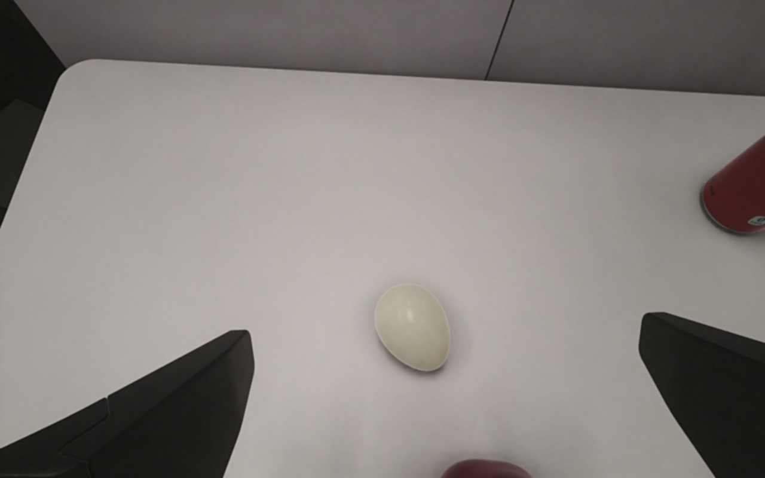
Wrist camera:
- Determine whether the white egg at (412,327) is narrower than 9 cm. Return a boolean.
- true
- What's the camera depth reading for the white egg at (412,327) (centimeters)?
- 31.3 cm
